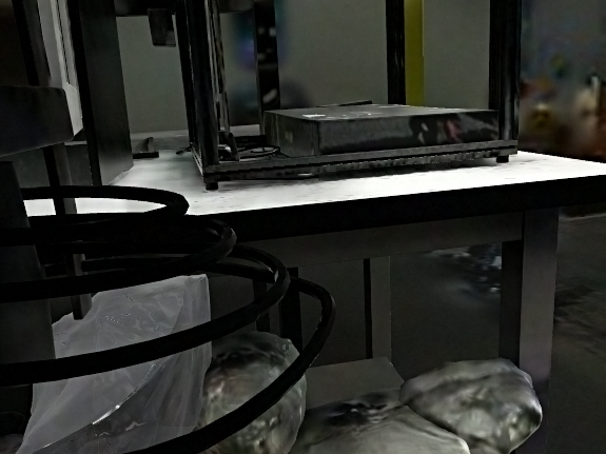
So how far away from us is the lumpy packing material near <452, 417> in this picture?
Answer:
Roughly 67.8 cm
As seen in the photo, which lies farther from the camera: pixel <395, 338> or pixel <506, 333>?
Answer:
Pixel <395, 338>
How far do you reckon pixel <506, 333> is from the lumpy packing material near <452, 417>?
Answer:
Roughly 16.7 cm
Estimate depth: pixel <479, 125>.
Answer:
Roughly 71.1 cm
